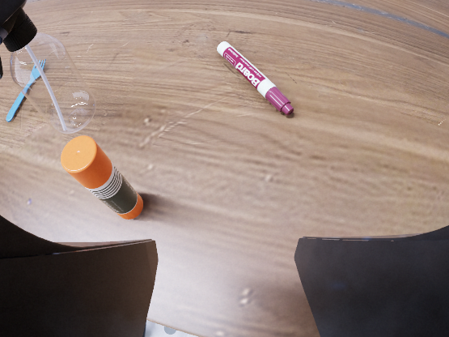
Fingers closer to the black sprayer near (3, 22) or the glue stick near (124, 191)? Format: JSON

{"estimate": "glue stick"}

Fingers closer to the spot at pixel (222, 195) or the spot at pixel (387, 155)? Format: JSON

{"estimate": "spot at pixel (222, 195)"}

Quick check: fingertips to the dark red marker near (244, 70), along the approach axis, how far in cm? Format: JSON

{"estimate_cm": 23}

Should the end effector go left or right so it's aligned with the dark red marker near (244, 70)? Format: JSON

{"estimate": "right"}

